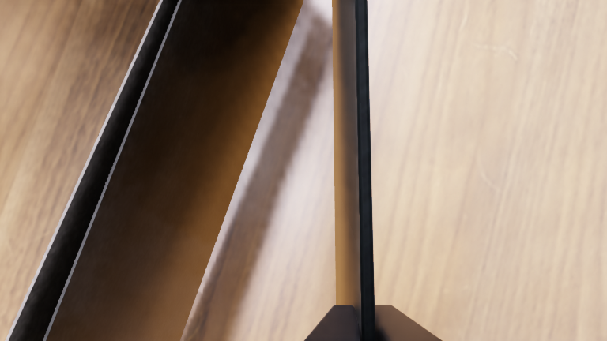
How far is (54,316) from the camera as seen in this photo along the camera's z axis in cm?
9.9

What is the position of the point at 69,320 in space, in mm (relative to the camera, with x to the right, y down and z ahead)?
(-45, 29, 105)

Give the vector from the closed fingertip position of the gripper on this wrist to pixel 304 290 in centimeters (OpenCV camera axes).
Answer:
(-1.0, 2.0, 12.5)

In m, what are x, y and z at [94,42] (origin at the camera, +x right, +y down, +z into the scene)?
(-0.094, -0.058, 0.246)

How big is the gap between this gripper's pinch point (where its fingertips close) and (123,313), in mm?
60

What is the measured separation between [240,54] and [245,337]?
125 millimetres

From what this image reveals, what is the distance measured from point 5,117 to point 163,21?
16.6cm

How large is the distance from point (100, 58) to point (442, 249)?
0.172m

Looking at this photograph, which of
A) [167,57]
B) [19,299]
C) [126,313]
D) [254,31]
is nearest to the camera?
[167,57]

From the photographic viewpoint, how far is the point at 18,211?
23.6cm

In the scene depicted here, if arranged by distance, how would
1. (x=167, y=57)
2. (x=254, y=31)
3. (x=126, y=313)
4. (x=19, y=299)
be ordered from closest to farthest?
(x=167, y=57) → (x=126, y=313) → (x=254, y=31) → (x=19, y=299)

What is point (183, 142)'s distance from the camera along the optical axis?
0.445 feet

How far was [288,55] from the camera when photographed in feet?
0.806

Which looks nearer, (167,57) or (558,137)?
(167,57)

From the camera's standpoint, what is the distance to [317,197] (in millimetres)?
237

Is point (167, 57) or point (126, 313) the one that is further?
point (126, 313)

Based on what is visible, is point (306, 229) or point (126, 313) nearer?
point (126, 313)

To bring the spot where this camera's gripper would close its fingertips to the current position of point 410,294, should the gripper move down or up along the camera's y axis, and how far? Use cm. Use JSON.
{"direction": "down", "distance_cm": 2.1}

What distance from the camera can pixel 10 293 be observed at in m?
0.231

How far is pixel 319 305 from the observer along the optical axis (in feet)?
0.756

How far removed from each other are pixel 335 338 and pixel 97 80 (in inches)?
7.73

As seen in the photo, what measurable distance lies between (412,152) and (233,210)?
8.2 cm

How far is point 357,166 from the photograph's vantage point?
3.68 inches

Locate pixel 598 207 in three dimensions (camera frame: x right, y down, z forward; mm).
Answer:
(127, 16, 236)

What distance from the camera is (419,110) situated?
0.242 meters

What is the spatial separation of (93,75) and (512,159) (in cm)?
18.8

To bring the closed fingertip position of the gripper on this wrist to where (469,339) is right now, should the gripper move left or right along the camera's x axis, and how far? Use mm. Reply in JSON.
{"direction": "right", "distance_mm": 58}
